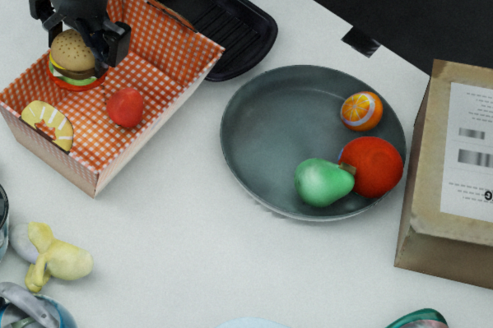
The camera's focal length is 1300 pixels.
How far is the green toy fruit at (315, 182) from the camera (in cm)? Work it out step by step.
Real size ≈ 7.4 cm
Endpoints: (293, 179), (352, 188)
Size in the image = √((352 - 293)² + (188 - 179)²) = 60 px
Depth = focal length · real size / size in the image = 1300 · 7.4 / 60 = 160.3 cm
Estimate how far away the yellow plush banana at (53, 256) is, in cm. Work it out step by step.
Real size ≈ 7.5 cm
Endpoints: (41, 222), (62, 279)
Size in the image = √((62 - 41)² + (279 - 222)²) = 61 px
Depth = focal length · real size / size in the image = 1300 · 7.5 / 61 = 159.8 cm
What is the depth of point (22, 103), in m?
1.717
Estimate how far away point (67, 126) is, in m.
1.619
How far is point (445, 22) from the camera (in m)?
2.917
